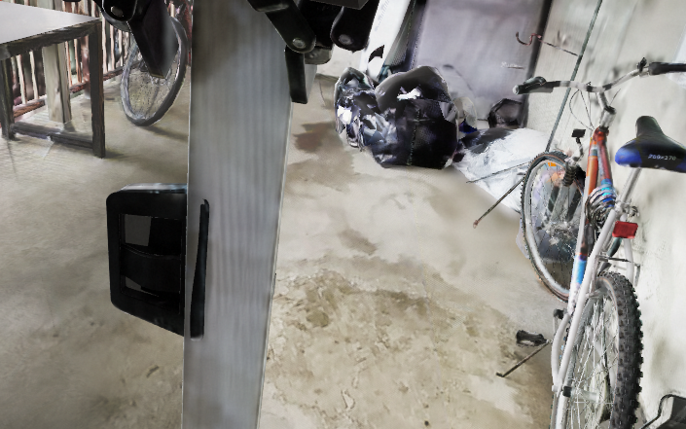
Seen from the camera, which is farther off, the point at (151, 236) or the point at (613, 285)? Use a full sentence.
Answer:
Depth comparison of the point at (151, 236) and the point at (613, 285): the farther is the point at (613, 285).
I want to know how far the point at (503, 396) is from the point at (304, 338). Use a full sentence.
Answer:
As the crow flies, the point at (503, 396) to the point at (304, 338) is 0.70m.
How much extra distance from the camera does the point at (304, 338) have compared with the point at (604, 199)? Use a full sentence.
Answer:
Along the optical axis, the point at (304, 338) is offset behind the point at (604, 199) by 0.38m.
